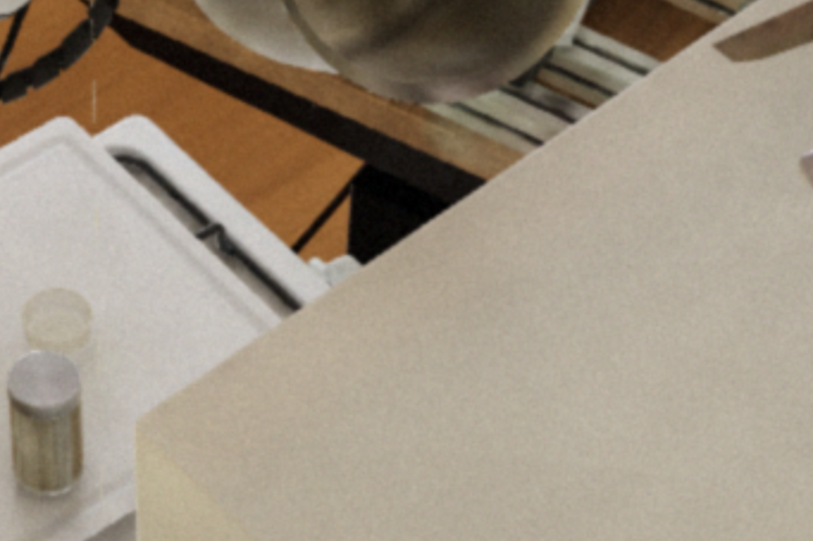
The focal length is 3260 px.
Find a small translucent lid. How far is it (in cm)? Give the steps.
Pixel: (60, 325)
Edges: (22, 321), (90, 321)
Apparent span = 90 - 22 = 68 px
True span ≈ 4.3 cm
Distance from the camera = focal length * true span / apparent span = 3260 * 4.3 / 68 = 206.1 cm
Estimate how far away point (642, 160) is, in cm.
131.0
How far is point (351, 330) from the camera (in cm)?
124.3
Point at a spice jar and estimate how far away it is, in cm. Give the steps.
Pixel: (56, 465)
Edges: (12, 449), (82, 447)
Apparent span = sqrt((82 - 12)^2 + (449 - 447)^2) = 70 px
True span ≈ 4.3 cm
Distance from the camera = focal length * true span / apparent span = 3260 * 4.3 / 70 = 200.3 cm
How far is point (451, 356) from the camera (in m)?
1.239
